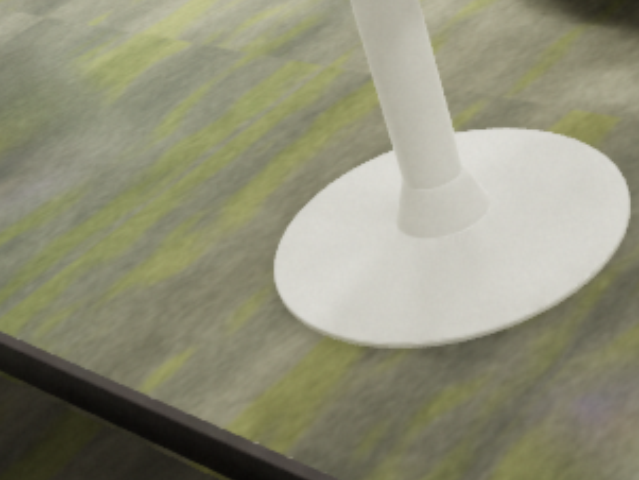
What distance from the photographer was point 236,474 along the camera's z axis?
3.388 feet

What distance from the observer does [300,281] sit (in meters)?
1.207

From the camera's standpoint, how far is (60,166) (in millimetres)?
1515

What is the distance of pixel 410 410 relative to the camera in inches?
41.35

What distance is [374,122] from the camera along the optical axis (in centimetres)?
141.1

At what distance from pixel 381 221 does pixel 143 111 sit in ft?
1.429

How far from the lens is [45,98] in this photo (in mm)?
1665

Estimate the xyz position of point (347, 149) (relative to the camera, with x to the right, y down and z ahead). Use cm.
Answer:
(2.6, -8.5, 138.1)

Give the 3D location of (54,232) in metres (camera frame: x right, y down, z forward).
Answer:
(-0.252, -0.007, 1.405)

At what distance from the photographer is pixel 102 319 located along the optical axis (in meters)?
1.257

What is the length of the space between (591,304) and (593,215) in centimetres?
10.2

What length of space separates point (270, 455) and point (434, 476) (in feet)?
0.361

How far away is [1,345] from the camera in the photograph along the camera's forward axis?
1201mm

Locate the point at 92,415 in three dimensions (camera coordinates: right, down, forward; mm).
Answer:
(-176, 135, 1150)

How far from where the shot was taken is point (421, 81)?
3.679 ft
